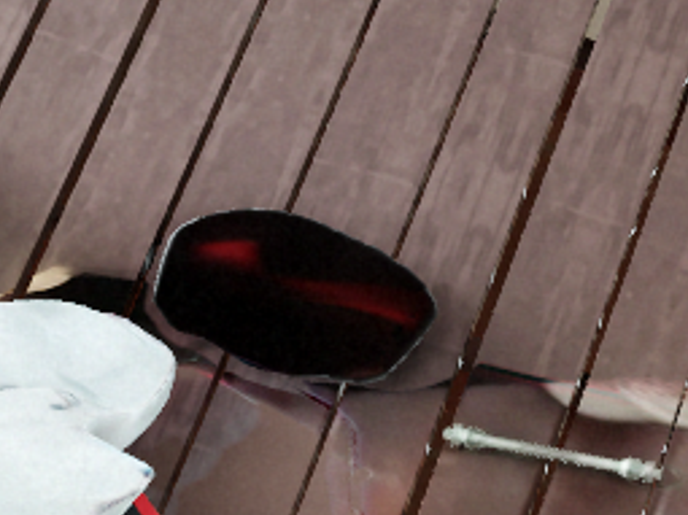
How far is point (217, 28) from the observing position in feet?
8.949

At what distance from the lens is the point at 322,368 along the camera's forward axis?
256.0 cm

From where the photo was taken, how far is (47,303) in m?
2.484

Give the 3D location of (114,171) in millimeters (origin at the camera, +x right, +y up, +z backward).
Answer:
(-150, 57, -2657)

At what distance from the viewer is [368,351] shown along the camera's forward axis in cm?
255.0

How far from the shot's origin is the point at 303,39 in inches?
107.39

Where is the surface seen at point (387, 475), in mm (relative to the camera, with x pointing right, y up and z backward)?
(27, -137, -2543)

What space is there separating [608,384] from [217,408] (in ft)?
0.826

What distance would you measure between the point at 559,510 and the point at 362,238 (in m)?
0.235

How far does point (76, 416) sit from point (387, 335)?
10.08 inches

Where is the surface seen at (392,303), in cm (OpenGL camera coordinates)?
(3.1, -2.9, -255.8)

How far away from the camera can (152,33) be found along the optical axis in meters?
2.721

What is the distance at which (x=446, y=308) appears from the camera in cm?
261.5

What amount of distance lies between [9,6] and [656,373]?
506 mm

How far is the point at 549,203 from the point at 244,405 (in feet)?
0.847

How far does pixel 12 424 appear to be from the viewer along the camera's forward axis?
7.740ft

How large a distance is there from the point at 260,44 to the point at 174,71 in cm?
6.3

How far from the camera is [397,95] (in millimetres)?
2707
